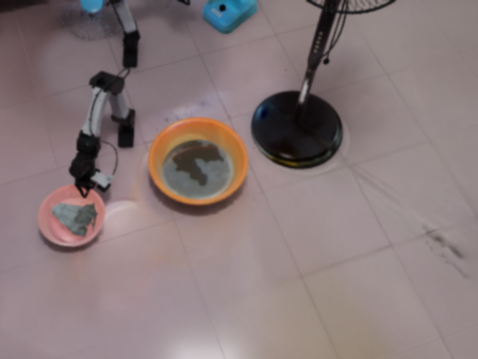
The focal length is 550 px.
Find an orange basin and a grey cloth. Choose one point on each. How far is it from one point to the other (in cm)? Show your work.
Orange basin: pixel (195, 147), depth ≈ 240.8 cm
Grey cloth: pixel (78, 214), depth ≈ 224.3 cm
Difference in the image plane ≈ 56.2 cm
Depth difference = 240.8 - 224.3 = 16.5 cm
Straight-line distance = √(difference in the image plane² + depth difference²) = √(56.2² + 16.5²) = 58.6 cm
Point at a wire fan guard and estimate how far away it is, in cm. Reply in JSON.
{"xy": [97, 4], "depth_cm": 267.8}
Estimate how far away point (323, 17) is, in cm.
187.3
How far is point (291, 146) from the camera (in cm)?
238.9
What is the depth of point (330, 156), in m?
2.404
